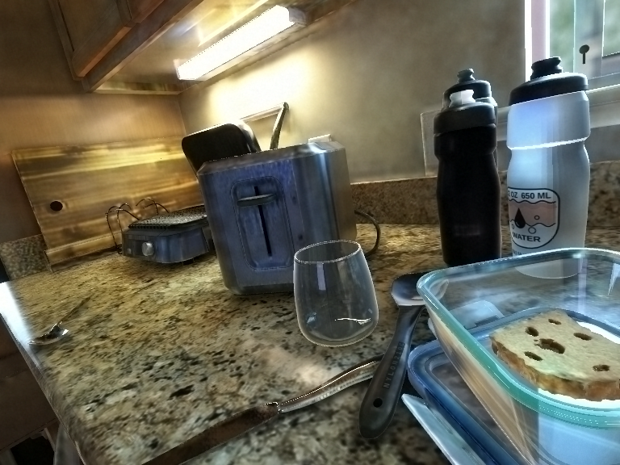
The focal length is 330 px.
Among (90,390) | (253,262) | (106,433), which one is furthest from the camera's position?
(253,262)

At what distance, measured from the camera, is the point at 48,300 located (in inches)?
24.54

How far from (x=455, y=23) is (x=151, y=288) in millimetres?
714

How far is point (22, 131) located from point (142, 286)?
2.121ft

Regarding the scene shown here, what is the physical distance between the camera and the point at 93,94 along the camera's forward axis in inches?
38.89

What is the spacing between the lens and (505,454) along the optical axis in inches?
7.03

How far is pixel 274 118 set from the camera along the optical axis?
905mm

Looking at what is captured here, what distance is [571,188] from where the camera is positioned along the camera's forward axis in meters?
0.337

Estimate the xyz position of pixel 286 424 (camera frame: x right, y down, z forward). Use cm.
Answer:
(-1.7, 13.9, 23.5)

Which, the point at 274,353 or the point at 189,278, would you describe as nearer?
the point at 274,353

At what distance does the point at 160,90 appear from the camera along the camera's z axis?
3.585 ft

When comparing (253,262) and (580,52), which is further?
(580,52)

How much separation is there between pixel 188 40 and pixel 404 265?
0.729 m

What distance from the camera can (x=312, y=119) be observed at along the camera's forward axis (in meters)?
0.824

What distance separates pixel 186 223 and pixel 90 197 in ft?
1.603

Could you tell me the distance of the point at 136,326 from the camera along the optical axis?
0.442 m

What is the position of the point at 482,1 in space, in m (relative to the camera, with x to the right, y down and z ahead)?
(0.283, -0.380, 0.534)
